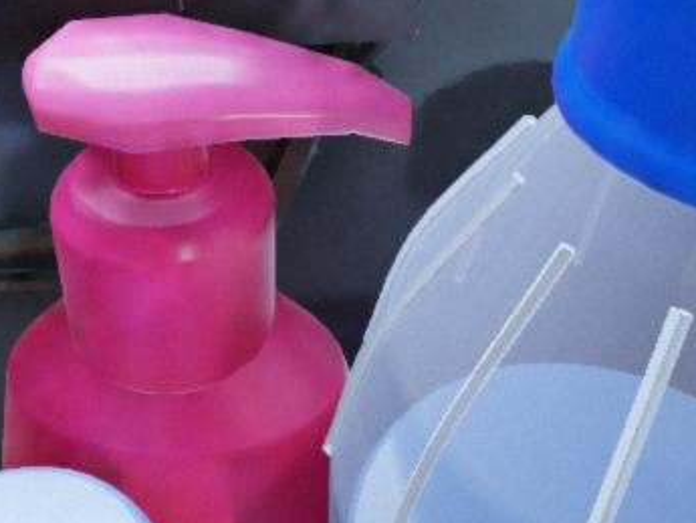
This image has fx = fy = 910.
sensor-to-point x=226, y=97 distance (inches):
4.1
dist point x=61, y=489 to point x=226, y=97 (inches):
2.1
point x=241, y=521/point x=73, y=507 farther from lens:
point x=241, y=521
point x=277, y=455/point x=95, y=85 closer to camera:
point x=95, y=85
distant one of point x=61, y=489, point x=283, y=396:
point x=283, y=396
